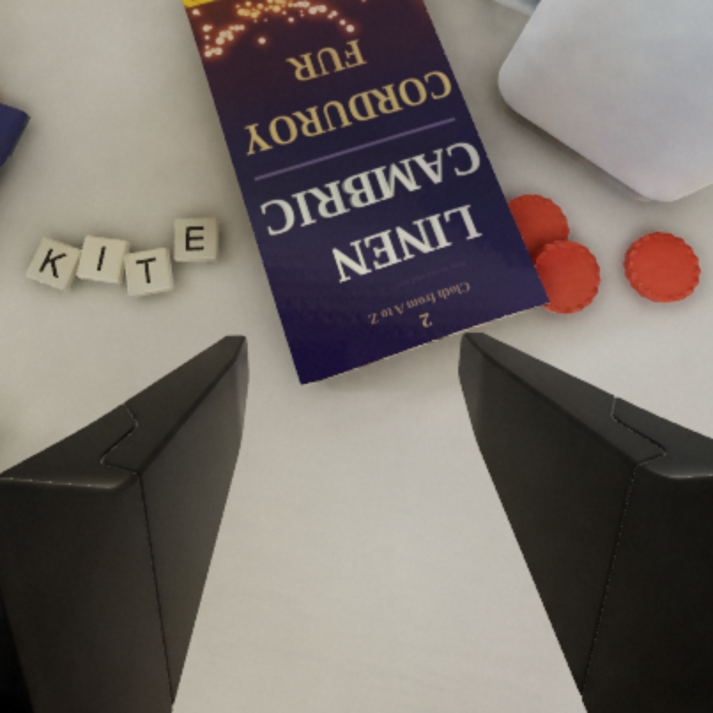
Out of the purple paperback book @ column 372, row 268 and the red chip @ column 667, row 280, which one is the farther away?
The red chip is the more distant one.
I'd like the distance from the camera to the letter tiles @ column 64, row 268.
Looks like 0.219 m.
Which of these is closer to the viewer: the spot at column 273, row 289 or the spot at column 45, row 582?
The spot at column 45, row 582 is nearer the lens.
Is the spot at column 554, row 321 in excess of 0.5 m from the lens?
no
What distance is the spot at column 160, row 319 from the camera at?
Estimated at 0.228 m.
does the camera sit more than 0.5 m from the spot at column 312, row 703
no
Determine the distance from the spot at column 526, row 299 to the purple paperback book @ column 372, row 268.
~0.062 m
